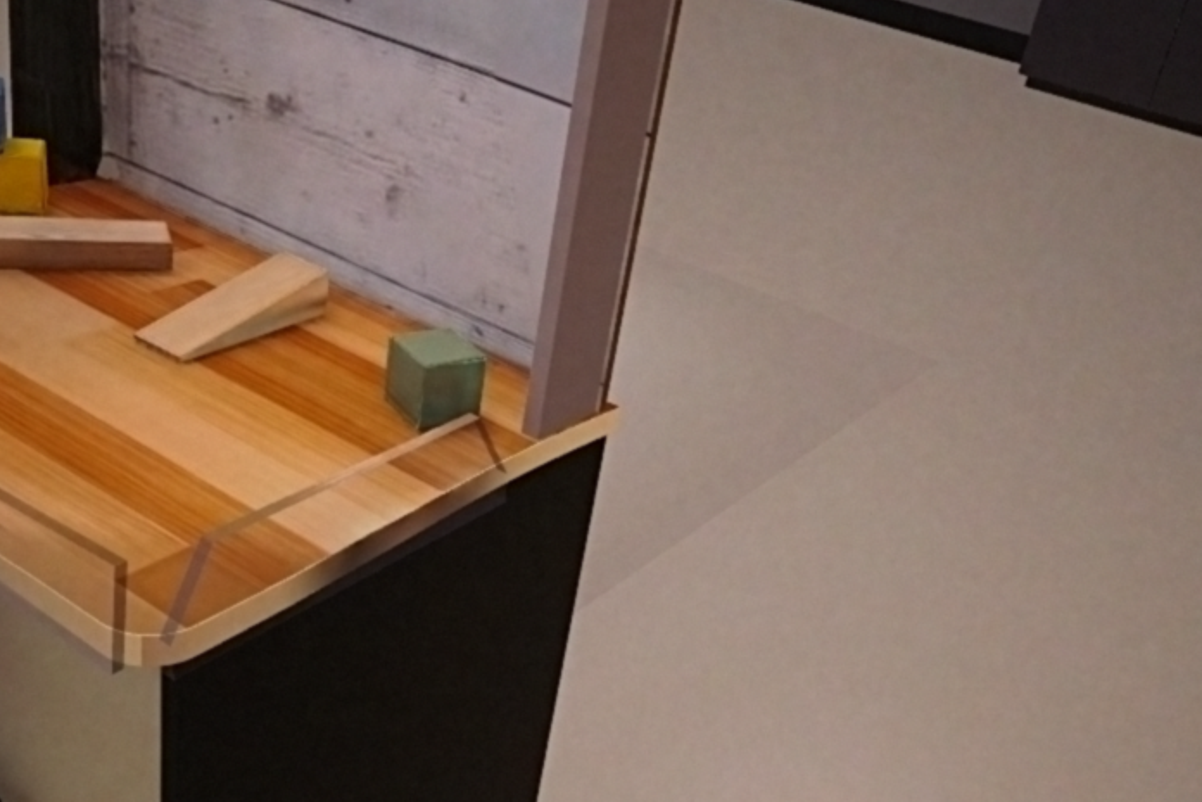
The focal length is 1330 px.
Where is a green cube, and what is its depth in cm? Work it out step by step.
Pixel: (441, 379)
Edge pixels: (385, 379), (483, 379)
Apparent size = 483 − 385 = 98 px
True size ≈ 4.1 cm
Distance from the camera = focal length × true size / apparent size = 1330 × 4.1 / 98 = 55.6 cm
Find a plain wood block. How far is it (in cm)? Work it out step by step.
Pixel: (232, 311)
Edge pixels: (138, 339), (329, 273)
Apparent size = √((329 − 138)² + (339 − 273)²) = 202 px
True size ≈ 9.1 cm
Distance from the camera = focal length × true size / apparent size = 1330 × 9.1 / 202 = 59.9 cm
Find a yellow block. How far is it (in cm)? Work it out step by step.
Pixel: (16, 168)
Edge pixels: (12, 138), (12, 212)
Apparent size = 212 − 138 = 74 px
True size ≈ 3.7 cm
Distance from the camera = focal length × true size / apparent size = 1330 × 3.7 / 74 = 66.5 cm
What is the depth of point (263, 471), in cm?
48.6
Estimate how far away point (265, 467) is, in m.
0.488
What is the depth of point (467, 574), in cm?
53.4
